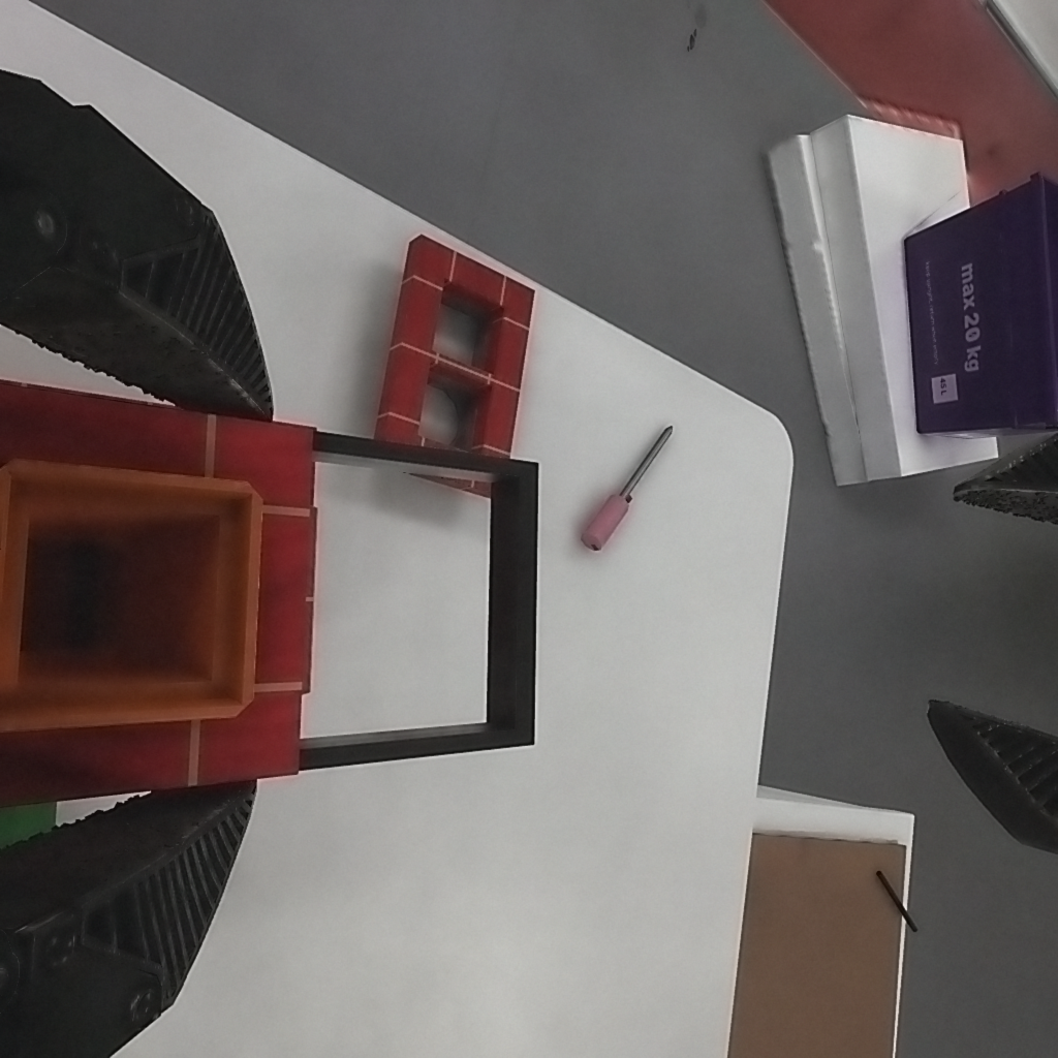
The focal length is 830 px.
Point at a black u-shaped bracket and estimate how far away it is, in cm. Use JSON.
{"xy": [511, 542], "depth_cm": 22.3}
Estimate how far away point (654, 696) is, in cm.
59.5
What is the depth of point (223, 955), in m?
0.406
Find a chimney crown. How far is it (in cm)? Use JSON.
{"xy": [480, 391], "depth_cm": 49.8}
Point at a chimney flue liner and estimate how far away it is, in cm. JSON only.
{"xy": [178, 580], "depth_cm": 17.4}
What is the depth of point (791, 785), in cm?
195.0
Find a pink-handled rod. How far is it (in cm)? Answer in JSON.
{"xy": [597, 531], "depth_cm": 54.8}
